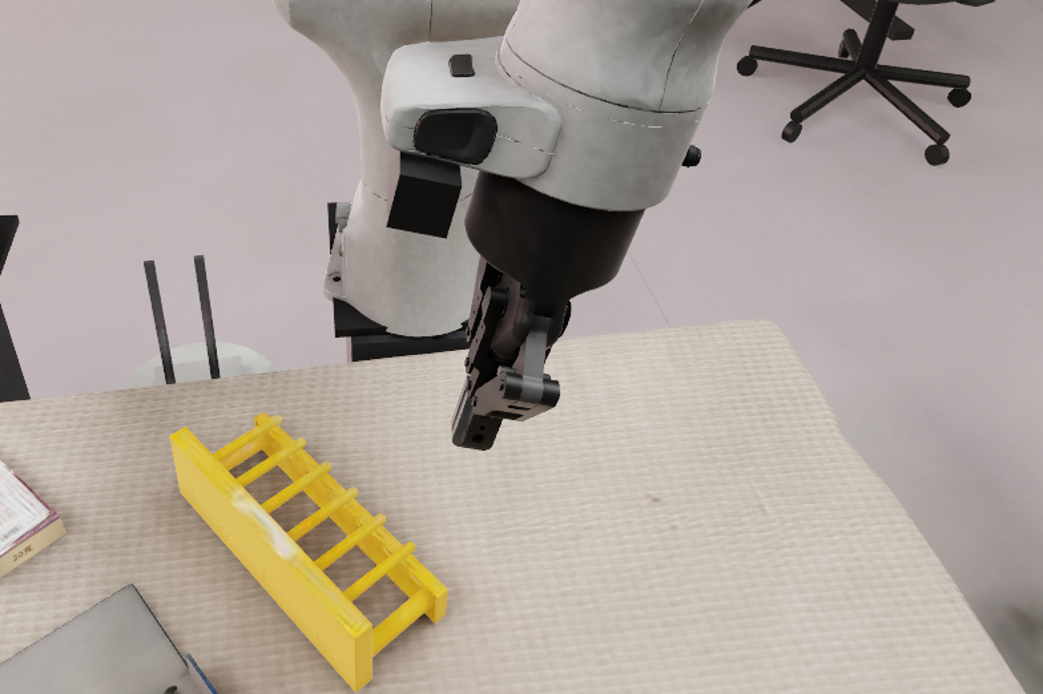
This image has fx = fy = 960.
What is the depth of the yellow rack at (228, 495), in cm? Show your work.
True size ≈ 18.6 cm
Opposite edges: (230, 442), (398, 634)
Size in pixels = √((398 - 230)² + (634 - 442)²) = 255 px
Distance from the camera = focal length · true size / size in pixels = 960 · 18.6 / 255 = 70.0 cm
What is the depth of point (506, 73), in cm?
38.3
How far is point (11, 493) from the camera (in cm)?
73.0
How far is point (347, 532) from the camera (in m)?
0.737
